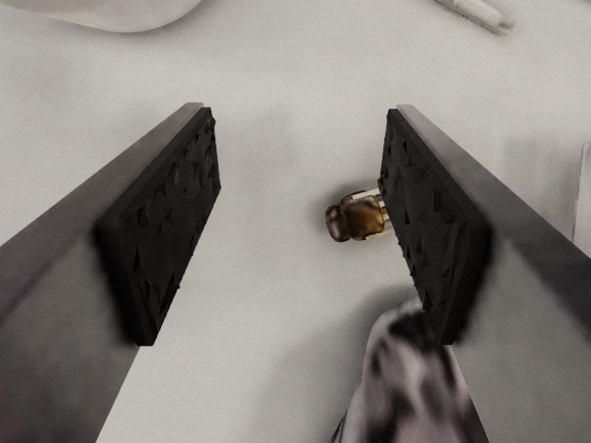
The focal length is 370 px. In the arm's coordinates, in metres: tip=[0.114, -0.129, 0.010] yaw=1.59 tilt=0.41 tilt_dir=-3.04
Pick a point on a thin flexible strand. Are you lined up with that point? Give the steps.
Thin flexible strand: at (475, 12)
Spot straight below the gripper: (306, 154)
Offset right in the picture ≈ 0.061 m
Offset up in the picture ≈ 0.052 m
Picture right, in the arm's axes = (cos(yaw), sin(yaw)) = (cos(1.59), sin(1.59)) = (-0.019, 1.000)
Picture up, in the arm's axes = (-sin(yaw), cos(yaw)) = (-1.000, -0.019)
Move = offset right × picture right + offset up × picture up = 0.061 × (-0.019, 1.000) + 0.052 × (-1.000, -0.019) = (-0.053, 0.060) m
New position = tip + move = (0.114, -0.129) + (-0.053, 0.060) = (0.061, -0.069) m
Distance to move = √((-0.053)² + 0.060²) = 0.080 m
Lined up (within 0.02 m)? 0.080 ≥ 0.02, so no
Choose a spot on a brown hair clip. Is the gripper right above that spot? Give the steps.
Brown hair clip: at (349, 215)
Spot straight below the gripper: (306, 154)
Offset right in the picture ≈ 0.017 m
Offset up in the picture ≈ -0.021 m
Picture right, in the arm's axes = (cos(yaw), sin(yaw)) = (cos(1.59), sin(1.59)) = (-0.019, 1.000)
Picture up, in the arm's axes = (-sin(yaw), cos(yaw)) = (-1.000, -0.019)
Move = offset right × picture right + offset up × picture up = 0.017 × (-0.019, 1.000) + (-0.021) × (-1.000, -0.019) = (0.021, 0.017) m
New position = tip + move = (0.114, -0.129) + (0.021, 0.017) = (0.135, -0.112) m
Distance to move = √(0.021² + 0.017²) = 0.027 m
Lined up (within 0.02 m)? 0.027 ≥ 0.02, so no
